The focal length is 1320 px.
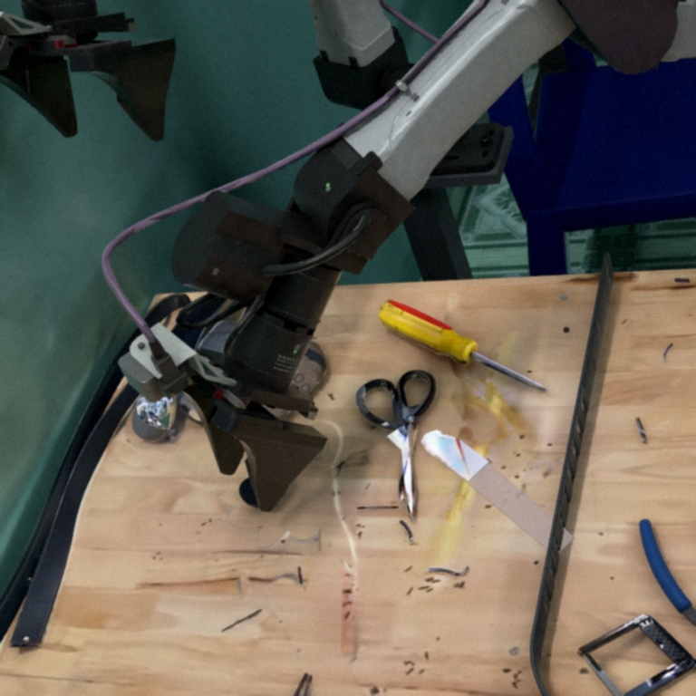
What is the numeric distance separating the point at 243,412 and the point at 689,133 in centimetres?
101.3

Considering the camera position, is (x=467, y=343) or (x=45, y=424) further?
(x=45, y=424)

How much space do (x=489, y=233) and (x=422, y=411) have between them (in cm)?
106.9

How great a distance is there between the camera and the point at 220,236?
0.960m

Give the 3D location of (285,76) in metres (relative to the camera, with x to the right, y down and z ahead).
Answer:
(-0.080, -0.345, 1.678)

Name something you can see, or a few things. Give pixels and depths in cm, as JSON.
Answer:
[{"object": "blue handled cutting pliers", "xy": [658, 563], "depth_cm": 94.4}, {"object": "black handled scissors", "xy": [409, 493], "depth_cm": 107.0}, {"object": "long black belt strap", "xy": [90, 441], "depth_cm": 121.2}, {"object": "black leather belt", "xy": [536, 646], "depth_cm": 92.4}, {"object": "metal belt buckle", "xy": [652, 633], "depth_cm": 90.4}, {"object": "flat translucent strip", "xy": [525, 506], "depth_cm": 103.0}]

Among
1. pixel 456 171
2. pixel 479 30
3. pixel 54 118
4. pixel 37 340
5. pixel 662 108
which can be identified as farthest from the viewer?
pixel 662 108

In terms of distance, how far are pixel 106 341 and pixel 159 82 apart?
1.170 ft

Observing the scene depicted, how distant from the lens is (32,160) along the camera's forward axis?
120.8 centimetres

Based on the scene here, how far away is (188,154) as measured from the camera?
1.463 m

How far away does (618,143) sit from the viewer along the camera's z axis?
1.812 metres

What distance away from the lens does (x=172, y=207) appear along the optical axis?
3.472ft

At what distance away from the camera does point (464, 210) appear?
7.278 feet

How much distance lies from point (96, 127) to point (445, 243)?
1.292 ft

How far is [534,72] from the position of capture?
2452 millimetres

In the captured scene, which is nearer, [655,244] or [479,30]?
[479,30]

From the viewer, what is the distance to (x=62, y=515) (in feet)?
3.814

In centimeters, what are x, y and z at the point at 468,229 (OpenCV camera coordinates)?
(20.0, -19.5, 217.9)
